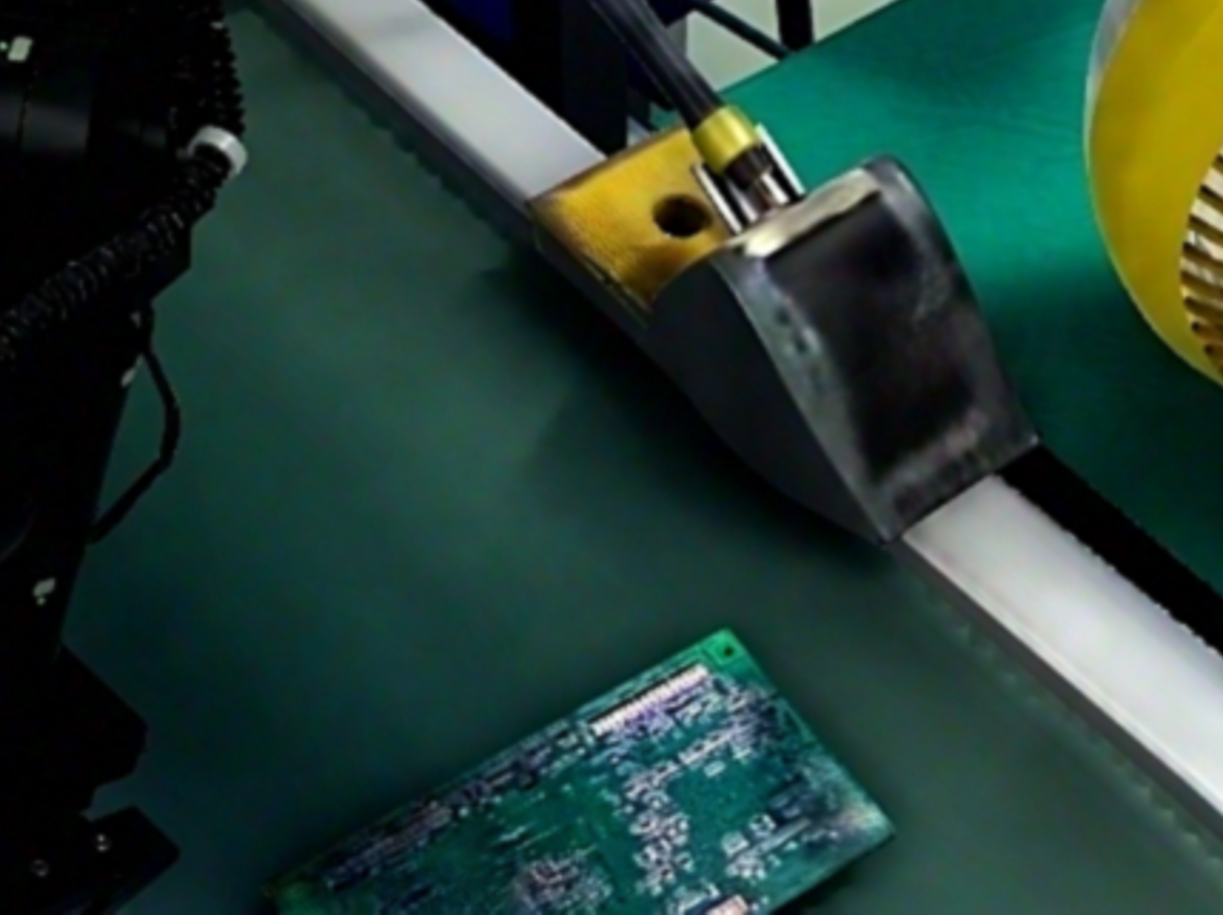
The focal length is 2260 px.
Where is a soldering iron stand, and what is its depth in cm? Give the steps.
Location: (819, 300)
Edges: (701, 414), (925, 194)
Apparent span = sqrt((925 - 701)^2 + (414 - 194)^2) = 314 px
Actual span: about 10.4 cm
Distance = focal length * actual span / apparent span = 2260 * 10.4 / 314 = 74.9 cm
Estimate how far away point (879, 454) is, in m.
0.73
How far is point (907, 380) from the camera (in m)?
0.73
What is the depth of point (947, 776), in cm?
68.8
